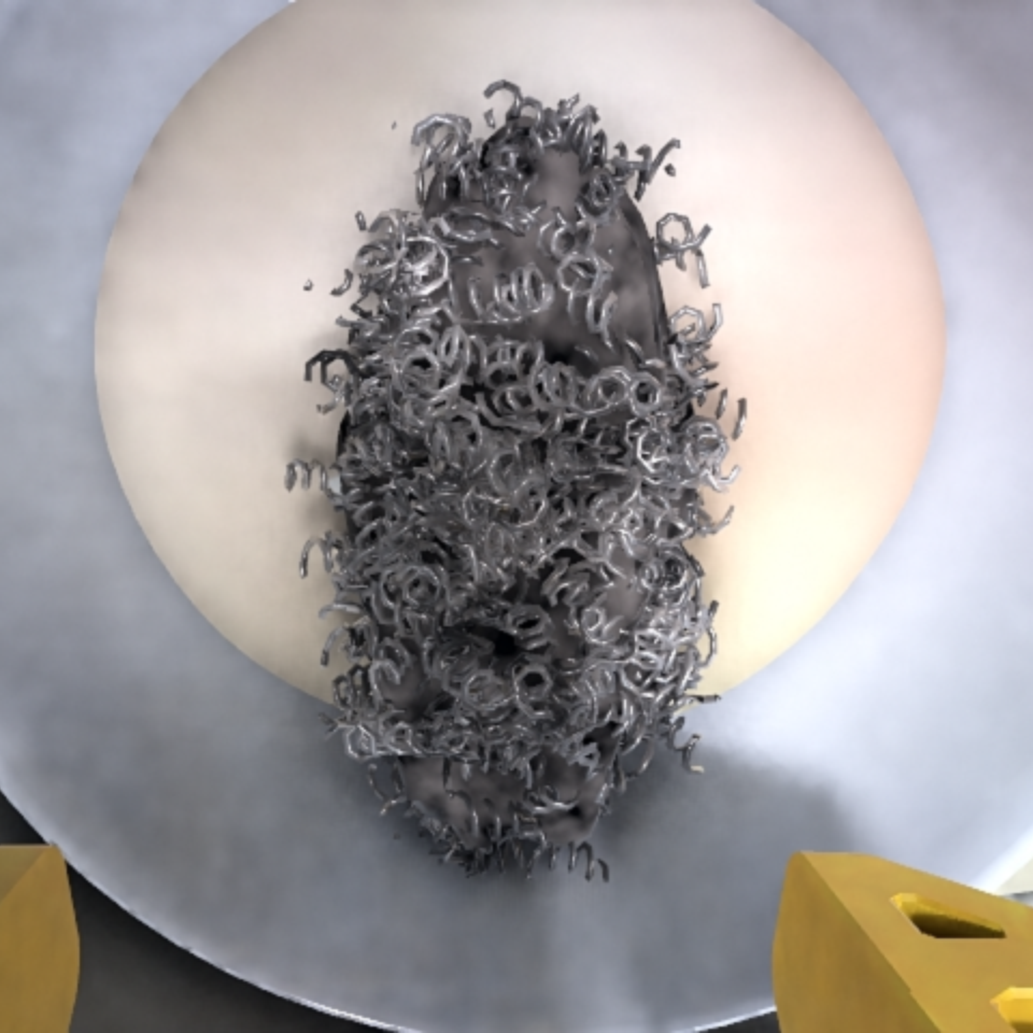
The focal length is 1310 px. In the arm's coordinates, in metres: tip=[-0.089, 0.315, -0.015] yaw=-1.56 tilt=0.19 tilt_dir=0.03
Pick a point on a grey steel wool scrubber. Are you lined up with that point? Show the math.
Grey steel wool scrubber: pixel (519, 478)
Going straight down, the gripper lands at: (424, 591)
Error right in the image ≈ 0.010 m
Error up in the image ≈ 0.015 m
Image right, in the arm's axes = (cos(yaw), sin(yaw)) = (cos(-1.56), sin(-1.56)) = (0.011, -1.000)
Image up, in the arm's axes = (-sin(yaw), cos(yaw)) = (1.000, 0.011)
Move = error right × image right + error up × image up = 0.010 × (0.011, -1.000) + 0.015 × (1.000, 0.011) = (0.015, -0.010) m
Target = tip + move = (-0.089, 0.315) + (0.015, -0.010) = (-0.074, 0.305) m
Length of the move = √(0.015² + (-0.010)²) = 0.018 m
Lined up (within 0.02 m)? 0.018 < 0.02, so yes
